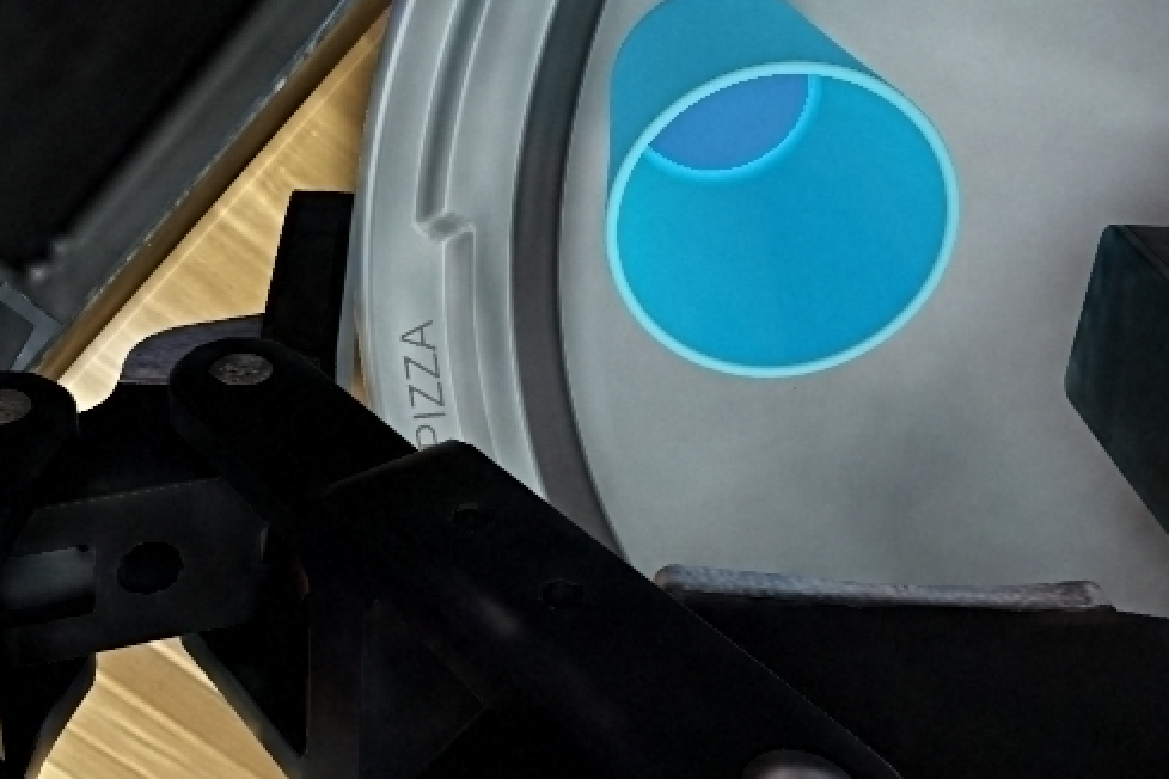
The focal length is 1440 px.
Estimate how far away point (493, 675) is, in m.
0.082
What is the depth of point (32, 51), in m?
1.014
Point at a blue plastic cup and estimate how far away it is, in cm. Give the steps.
Location: (842, 204)
Edge pixels: (610, 82), (910, 319)
Apparent size = √((910 − 610)² + (319 − 82)²) = 382 px
True size ≈ 5.3 cm
Distance = focal length × true size / apparent size = 1440 × 5.3 / 382 = 20.0 cm
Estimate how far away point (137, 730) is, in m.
0.288
